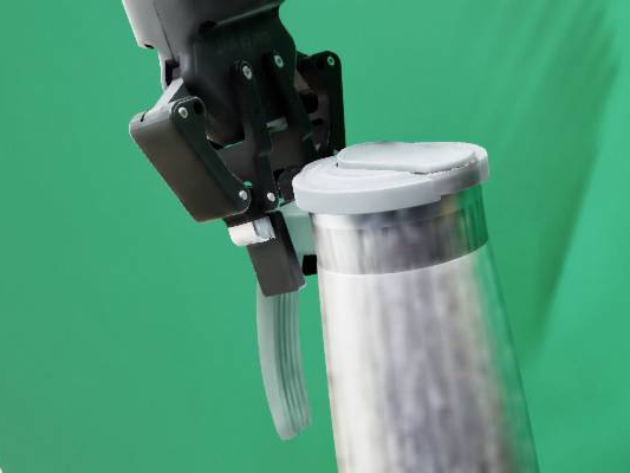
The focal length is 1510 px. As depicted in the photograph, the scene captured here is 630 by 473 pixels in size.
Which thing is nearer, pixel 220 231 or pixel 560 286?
pixel 560 286

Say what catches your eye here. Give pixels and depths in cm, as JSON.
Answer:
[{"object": "white lid", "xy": [393, 167], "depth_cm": 64.3}]

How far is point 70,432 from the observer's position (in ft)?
4.006

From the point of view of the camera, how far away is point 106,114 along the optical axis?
41.76 inches

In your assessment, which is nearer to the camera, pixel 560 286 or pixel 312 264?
pixel 312 264

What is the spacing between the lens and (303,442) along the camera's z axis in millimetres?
1079

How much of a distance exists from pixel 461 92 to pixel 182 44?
0.987 feet

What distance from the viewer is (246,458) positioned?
43.97 inches

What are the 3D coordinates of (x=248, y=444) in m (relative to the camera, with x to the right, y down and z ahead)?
(-0.049, 0.153, 1.110)

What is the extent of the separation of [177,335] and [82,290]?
0.088 meters

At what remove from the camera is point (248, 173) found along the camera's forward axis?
0.679m

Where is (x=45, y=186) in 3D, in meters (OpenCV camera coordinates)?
(-0.199, -0.037, 1.116)

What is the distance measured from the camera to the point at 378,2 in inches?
36.66

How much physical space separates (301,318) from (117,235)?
0.158 meters

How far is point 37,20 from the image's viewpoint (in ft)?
3.464

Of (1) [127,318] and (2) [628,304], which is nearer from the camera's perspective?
(2) [628,304]

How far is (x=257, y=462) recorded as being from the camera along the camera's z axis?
1.112 m

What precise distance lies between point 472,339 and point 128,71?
46.1cm
